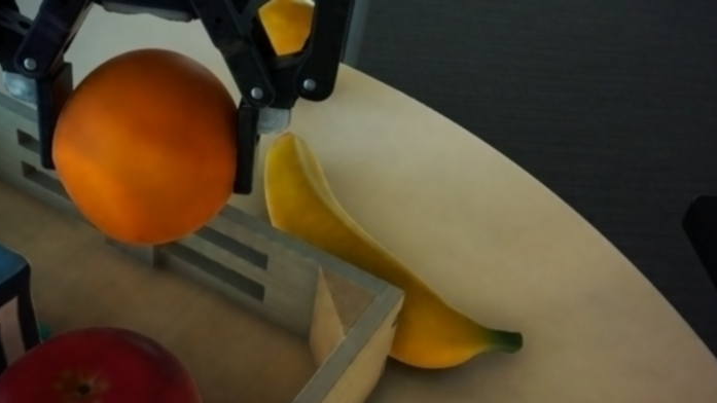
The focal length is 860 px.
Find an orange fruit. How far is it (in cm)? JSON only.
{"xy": [146, 148], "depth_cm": 29.8}
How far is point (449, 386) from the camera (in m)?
0.398
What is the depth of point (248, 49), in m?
0.297
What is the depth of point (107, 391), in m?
0.280
